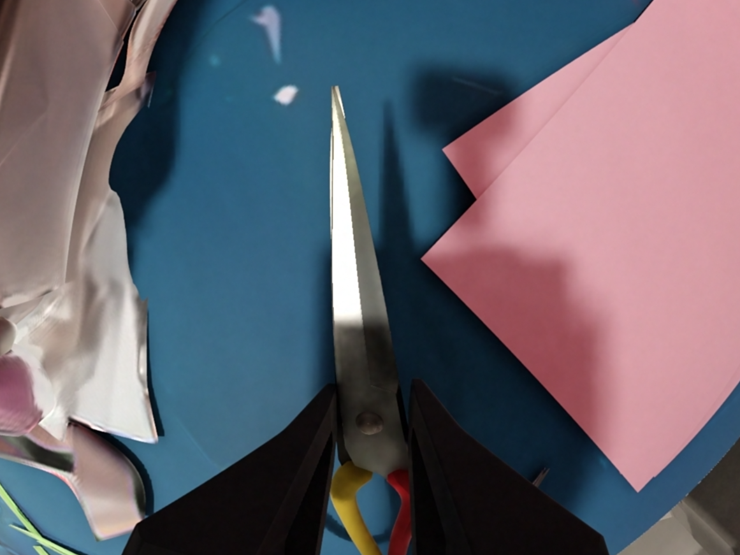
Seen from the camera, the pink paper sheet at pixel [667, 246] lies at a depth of 0.151 meters.
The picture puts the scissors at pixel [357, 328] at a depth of 0.098 meters.
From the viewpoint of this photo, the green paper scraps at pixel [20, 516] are 0.176 meters away.
